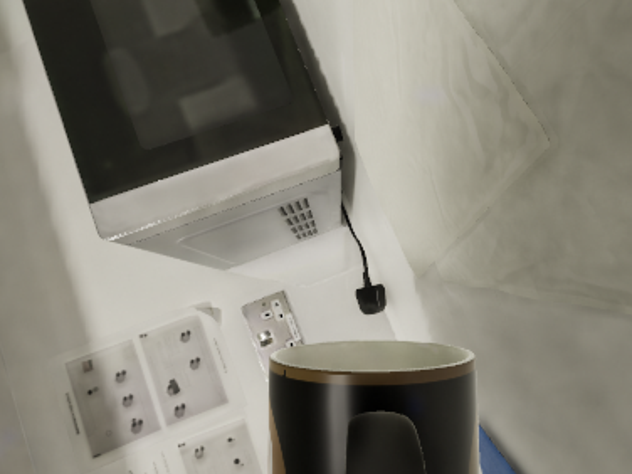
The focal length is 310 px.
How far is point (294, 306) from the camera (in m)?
0.59
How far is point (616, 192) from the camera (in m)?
0.07
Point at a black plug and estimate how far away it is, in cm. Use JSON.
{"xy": [367, 298], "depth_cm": 49.6}
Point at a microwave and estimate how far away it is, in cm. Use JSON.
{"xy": [180, 153], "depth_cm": 29.9}
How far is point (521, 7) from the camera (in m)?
0.08
